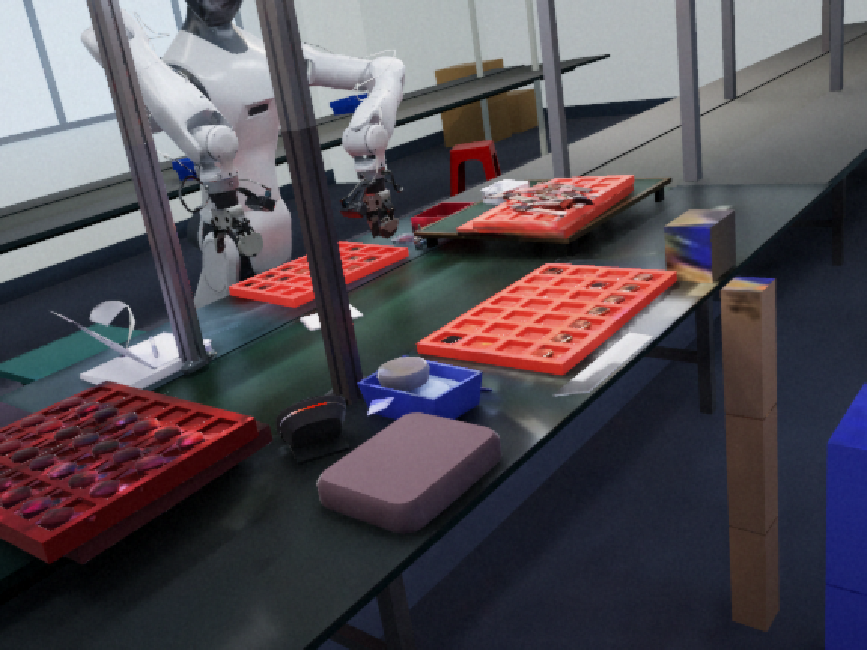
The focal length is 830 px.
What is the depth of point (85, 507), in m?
1.011
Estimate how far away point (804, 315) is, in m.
3.203
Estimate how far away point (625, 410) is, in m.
2.750
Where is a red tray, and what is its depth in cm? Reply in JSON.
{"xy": [91, 444], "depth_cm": 116.3}
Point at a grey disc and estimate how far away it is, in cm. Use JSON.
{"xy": [417, 373], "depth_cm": 128.9}
